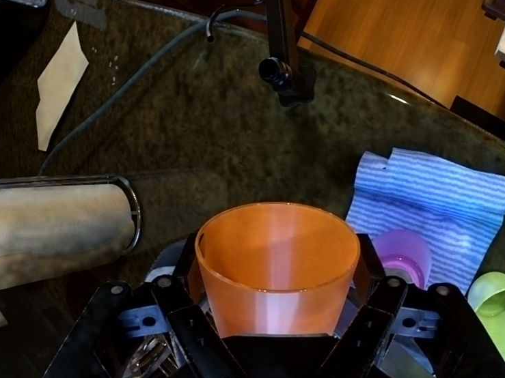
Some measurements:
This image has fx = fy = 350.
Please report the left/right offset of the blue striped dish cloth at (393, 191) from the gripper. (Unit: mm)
Best guess: 115 mm right.
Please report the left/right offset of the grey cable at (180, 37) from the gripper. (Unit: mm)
Best guess: 128 mm left.
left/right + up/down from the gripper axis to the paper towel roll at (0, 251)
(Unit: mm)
Shift 304 mm left and 83 mm down.
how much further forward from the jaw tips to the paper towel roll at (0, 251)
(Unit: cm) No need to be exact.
10 cm from the fingertips.
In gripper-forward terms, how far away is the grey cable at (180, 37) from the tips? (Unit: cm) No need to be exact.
Estimated 32 cm.
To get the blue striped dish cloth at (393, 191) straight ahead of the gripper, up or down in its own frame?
It's down.
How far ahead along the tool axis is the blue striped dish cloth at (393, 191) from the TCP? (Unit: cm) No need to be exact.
15 cm or so.
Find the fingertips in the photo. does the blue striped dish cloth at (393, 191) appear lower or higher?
The blue striped dish cloth at (393, 191) is higher in the photo.
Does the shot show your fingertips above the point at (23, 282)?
Yes.
